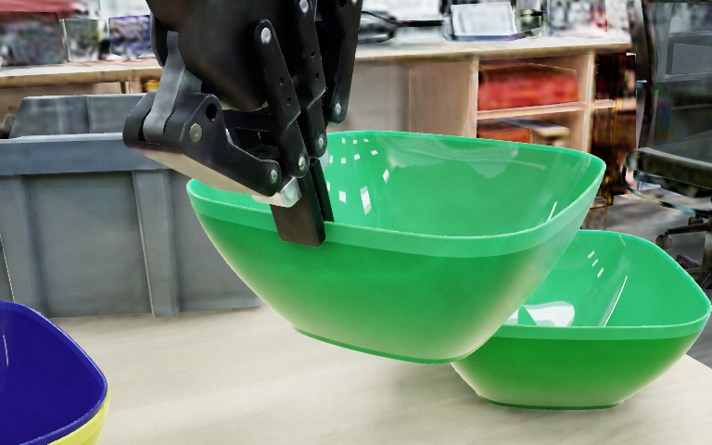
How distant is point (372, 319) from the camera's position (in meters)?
0.358

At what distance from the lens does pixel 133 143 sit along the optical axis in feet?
0.831

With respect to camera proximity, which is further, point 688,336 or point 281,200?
point 688,336

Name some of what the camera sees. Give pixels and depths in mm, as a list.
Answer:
- green bowl [441, 260]: 315 mm

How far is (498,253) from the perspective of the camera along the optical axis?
1.030ft

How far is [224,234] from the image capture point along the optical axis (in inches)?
14.58

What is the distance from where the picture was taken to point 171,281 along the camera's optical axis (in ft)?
2.227

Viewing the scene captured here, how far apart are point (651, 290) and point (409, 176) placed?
0.227m

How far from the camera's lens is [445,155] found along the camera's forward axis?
0.504 m

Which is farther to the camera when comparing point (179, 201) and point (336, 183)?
point (179, 201)

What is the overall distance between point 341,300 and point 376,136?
0.193 metres

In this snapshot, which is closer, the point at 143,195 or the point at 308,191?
the point at 308,191

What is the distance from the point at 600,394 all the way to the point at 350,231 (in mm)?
274

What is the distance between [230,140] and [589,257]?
12.56 inches

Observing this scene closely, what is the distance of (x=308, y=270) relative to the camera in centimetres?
35.1

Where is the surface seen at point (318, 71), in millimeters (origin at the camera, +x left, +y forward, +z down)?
(15, 297, -59)

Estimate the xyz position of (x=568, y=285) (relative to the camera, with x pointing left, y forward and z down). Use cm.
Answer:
(-18.1, 64.6, 5.3)

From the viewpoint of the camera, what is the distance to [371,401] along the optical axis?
0.548 metres
